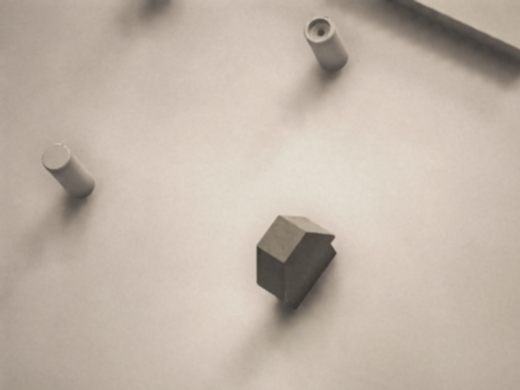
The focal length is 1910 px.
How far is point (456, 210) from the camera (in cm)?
48.6
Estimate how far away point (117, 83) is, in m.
0.53
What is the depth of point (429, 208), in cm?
48.8
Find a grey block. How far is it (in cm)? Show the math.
Position in the image: (293, 262)
Endpoints: (267, 290), (315, 223)
Size in the image = sqrt((315 - 267)^2 + (290 - 223)^2) = 82 px
Actual size ≈ 2.1 cm
Distance from the camera = focal length * actual size / size in the image = 1910 * 2.1 / 82 = 48.9 cm
